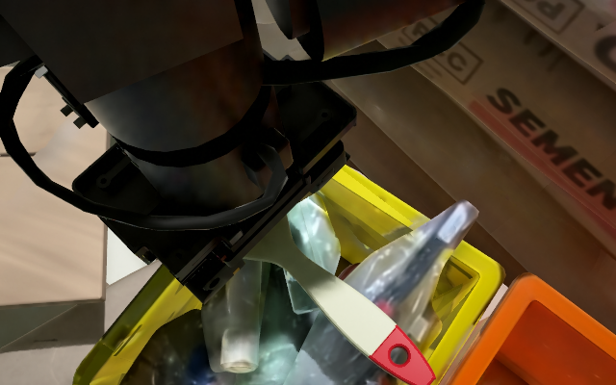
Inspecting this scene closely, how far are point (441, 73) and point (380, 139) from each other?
159 millimetres

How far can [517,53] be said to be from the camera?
40.5 cm

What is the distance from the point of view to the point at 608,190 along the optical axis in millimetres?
420

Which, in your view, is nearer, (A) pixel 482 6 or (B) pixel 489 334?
(A) pixel 482 6

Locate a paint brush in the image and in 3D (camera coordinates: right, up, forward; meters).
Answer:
(373,334), at (0.033, -0.071, 0.299)

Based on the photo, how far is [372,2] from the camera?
15.5 centimetres

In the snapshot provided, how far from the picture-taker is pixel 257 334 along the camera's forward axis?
334mm

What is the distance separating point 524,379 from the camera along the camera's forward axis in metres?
0.456

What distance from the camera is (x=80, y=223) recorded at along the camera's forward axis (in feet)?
2.311

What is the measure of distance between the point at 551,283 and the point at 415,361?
28.2 centimetres

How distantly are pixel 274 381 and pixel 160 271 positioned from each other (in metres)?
0.092

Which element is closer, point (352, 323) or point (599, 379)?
point (352, 323)

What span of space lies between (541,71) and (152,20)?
0.351 metres

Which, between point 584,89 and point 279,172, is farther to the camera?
point 584,89

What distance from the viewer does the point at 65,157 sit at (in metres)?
0.732

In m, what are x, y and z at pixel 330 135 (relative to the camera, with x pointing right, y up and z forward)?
(0.009, 0.023, 0.243)

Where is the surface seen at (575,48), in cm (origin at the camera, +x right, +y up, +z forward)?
(16.7, 9.0, 37.4)

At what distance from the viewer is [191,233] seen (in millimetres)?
232
